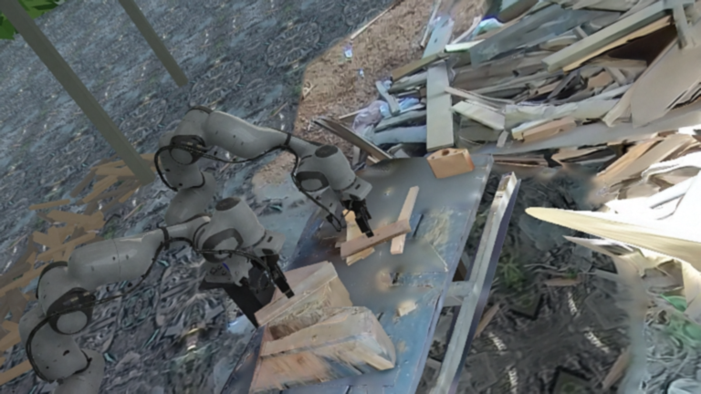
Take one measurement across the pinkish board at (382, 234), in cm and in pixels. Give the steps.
Real span ≈ 25.3 cm
Edges: (340, 252), (408, 224)
Span in the image = sqrt((408 - 340)^2 + (252 - 224)^2) = 74 px
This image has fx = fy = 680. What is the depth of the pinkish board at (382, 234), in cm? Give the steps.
Distance from the camera = focal length * real span / span in the image = 680 * 25.3 / 74 = 232.5 cm
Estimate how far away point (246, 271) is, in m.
1.860
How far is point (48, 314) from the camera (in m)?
1.607
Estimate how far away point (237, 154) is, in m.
2.099
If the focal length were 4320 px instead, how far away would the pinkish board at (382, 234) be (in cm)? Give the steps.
Distance from the camera = focal length * real span / span in the image = 4320 * 25.3 / 74 = 1477.0 cm
